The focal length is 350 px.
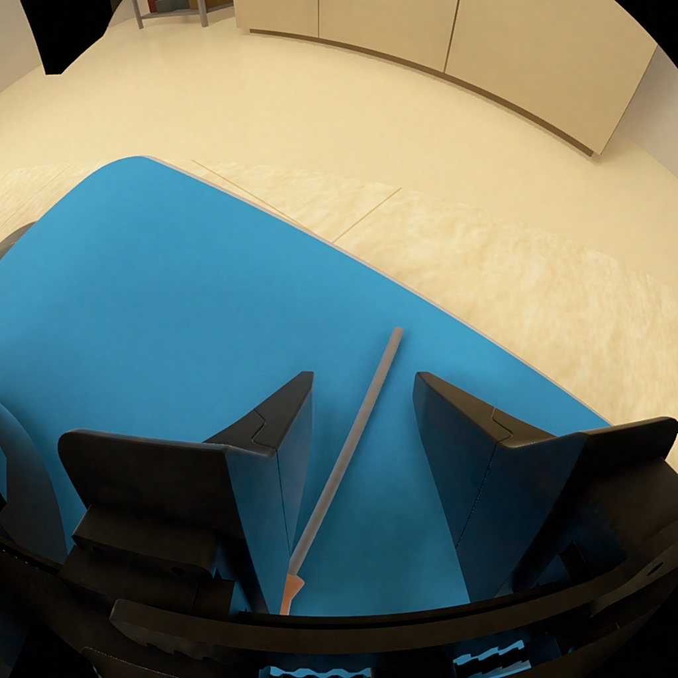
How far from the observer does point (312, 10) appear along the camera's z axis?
0.868 meters

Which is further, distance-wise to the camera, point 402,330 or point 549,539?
point 402,330

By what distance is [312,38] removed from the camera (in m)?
1.036

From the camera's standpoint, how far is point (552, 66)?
586 mm

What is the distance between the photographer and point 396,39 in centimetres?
81.2

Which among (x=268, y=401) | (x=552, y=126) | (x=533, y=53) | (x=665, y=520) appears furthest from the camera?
(x=552, y=126)

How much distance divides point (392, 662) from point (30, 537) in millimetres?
123

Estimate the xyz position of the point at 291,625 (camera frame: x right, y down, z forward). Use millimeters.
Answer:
(-7, 41, 37)

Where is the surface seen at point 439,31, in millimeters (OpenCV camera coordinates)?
(299, -911, 708)

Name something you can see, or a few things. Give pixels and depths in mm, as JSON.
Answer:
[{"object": "screwdriver", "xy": [365, 409], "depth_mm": 124}]

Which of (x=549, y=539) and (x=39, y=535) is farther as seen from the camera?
(x=39, y=535)

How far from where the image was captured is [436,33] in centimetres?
72.0

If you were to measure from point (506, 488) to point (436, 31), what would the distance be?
117.9cm

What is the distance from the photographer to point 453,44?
2.362ft

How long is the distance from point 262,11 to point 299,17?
0.225 metres

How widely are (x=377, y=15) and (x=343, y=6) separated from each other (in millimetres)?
145

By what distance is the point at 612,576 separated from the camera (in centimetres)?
2.7

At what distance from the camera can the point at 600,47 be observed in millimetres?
450
